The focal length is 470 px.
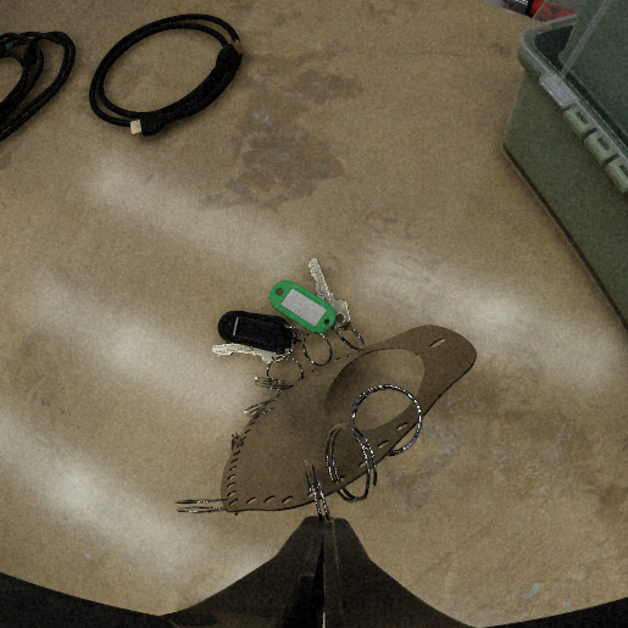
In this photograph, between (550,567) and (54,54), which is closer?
(550,567)

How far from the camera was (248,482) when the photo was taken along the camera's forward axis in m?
0.169

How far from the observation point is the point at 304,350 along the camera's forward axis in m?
0.304

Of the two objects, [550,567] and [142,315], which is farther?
[142,315]

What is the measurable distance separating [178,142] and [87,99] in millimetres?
131

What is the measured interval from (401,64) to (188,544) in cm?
41.6

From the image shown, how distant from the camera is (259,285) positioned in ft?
1.059

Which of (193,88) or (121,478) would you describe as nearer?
(121,478)

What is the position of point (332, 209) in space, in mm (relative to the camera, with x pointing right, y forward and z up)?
(13, 334, 76)

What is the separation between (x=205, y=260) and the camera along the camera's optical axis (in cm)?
33.2

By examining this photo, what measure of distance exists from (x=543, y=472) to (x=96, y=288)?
0.341 metres

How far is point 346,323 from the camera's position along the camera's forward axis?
0.307 meters

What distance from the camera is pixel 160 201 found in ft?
1.146

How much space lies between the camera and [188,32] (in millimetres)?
405

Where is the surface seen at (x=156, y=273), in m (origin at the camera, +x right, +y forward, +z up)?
(-0.116, 0.332, 0.028)

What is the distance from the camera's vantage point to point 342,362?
279 mm

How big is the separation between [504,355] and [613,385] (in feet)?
0.285

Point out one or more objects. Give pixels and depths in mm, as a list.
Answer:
- coiled black cable [32, 53]: 408 mm
- metal key holder plate [285, 454]: 180 mm
